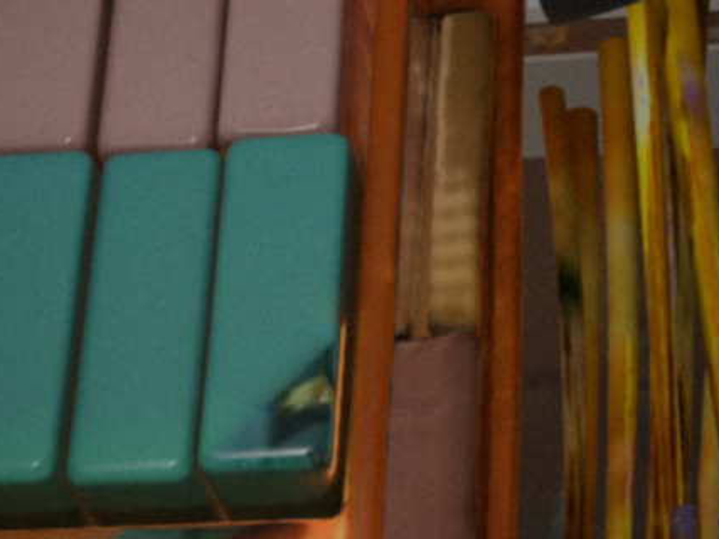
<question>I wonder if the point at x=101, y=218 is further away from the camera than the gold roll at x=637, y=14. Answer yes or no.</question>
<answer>no</answer>
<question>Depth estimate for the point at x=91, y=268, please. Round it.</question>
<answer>Relative to the camera, the point at x=91, y=268 sits at a depth of 1.1 m.</answer>
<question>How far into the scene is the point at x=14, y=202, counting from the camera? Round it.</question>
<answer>From where the picture was taken, the point at x=14, y=202 is about 1.1 m away.</answer>
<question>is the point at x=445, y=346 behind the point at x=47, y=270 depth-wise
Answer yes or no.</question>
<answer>yes</answer>
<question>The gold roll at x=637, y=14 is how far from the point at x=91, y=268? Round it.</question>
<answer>The actual distance between the point at x=91, y=268 and the gold roll at x=637, y=14 is close to 0.4 m.</answer>
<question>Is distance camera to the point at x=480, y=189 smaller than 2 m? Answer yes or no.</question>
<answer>yes</answer>
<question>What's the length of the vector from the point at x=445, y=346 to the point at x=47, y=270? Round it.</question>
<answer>The point at x=445, y=346 and the point at x=47, y=270 are 0.3 m apart.</answer>
